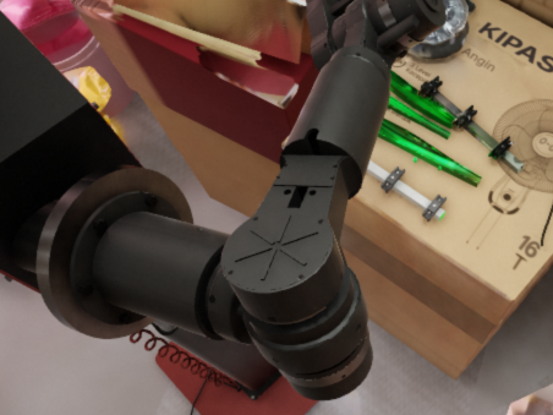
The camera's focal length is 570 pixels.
Where along the depth axis is the green plastic holder at (443, 119), counting from the camera? Report lengths in inches. Leave out the unit.
40.3
Say the depth of the point at (291, 398). Report lengths in inches. Leave out the unit.
69.6
The point at (449, 223) is how far from the camera? Report lengths in inches. Leave out the unit.
37.2
Tell me the distance from the camera to the point at (365, 312). Report lengths in inches. Leave out the unit.
18.4
Can you tell how far the point at (346, 241) is from the camera? Report lengths in inches. Leave out the unit.
50.4
Ranking the point at (430, 102) and the point at (262, 171) by distance from the camera, which comes out farther?
point at (262, 171)
